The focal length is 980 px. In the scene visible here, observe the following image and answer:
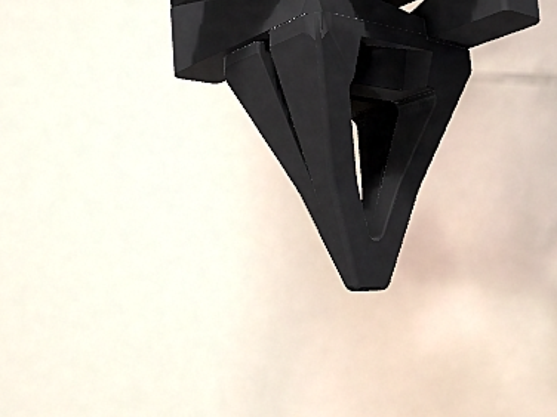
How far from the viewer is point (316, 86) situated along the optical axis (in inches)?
10.67

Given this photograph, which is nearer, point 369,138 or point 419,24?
point 419,24

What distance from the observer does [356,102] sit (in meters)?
0.308

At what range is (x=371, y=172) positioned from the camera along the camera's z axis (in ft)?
1.015

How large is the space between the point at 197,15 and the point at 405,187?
3.30 inches

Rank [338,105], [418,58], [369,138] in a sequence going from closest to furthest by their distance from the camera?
[338,105] → [418,58] → [369,138]

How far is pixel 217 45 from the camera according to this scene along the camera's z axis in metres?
0.300

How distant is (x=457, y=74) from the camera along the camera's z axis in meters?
0.302

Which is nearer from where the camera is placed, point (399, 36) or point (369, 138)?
point (399, 36)

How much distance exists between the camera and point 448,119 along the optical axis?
0.997ft

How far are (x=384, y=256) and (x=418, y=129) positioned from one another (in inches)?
1.60

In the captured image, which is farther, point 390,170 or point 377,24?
point 390,170

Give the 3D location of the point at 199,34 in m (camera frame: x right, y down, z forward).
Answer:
(-0.025, -0.054, 0.308)

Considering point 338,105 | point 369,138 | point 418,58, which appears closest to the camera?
point 338,105

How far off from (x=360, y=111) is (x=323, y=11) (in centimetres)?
5.9

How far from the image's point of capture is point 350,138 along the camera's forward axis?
28.0 cm

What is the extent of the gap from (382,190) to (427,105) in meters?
0.029

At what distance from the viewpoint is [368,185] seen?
308 mm

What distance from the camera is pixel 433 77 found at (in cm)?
29.6

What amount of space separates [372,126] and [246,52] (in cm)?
5.4

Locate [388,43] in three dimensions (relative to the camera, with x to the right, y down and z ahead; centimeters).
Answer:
(3.2, -4.7, 28.3)

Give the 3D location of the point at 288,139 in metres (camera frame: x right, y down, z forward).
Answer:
(0.003, -0.020, 0.286)
